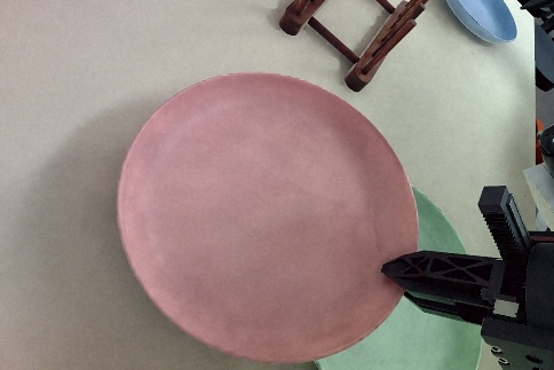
<question>Between the blue plate at 480,9 and the wooden dish rack at 361,75, what's the distance, in cm? Return JSON.</question>
<answer>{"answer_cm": 45.2}</answer>
<question>How much distance separates the camera from the pink plate at 295,267, in cm? Return JSON.</question>
<answer>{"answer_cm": 22.3}</answer>
<question>Guess how far the blue plate at 480,9 is from the lens. I need it in cm. Return JSON.</question>
<answer>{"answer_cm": 68.1}</answer>
<question>is the pink plate at 295,267 thinner than 9.9 centimetres across
Return JSON.</question>
<answer>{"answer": false}</answer>
